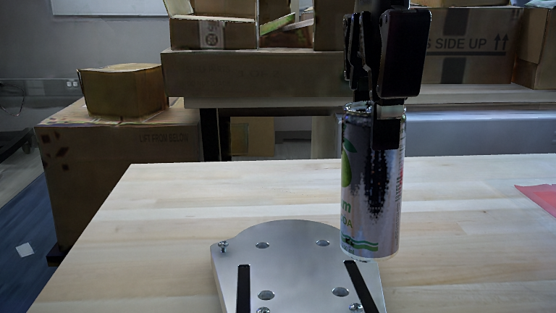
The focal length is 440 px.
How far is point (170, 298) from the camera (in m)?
0.45
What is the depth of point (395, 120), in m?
0.33
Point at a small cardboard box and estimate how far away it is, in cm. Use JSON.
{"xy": [119, 97], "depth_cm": 148.4}
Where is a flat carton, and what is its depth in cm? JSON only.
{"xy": [256, 73], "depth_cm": 131.9}
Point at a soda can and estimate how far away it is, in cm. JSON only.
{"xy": [362, 216], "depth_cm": 36.8}
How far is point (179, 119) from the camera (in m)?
1.52
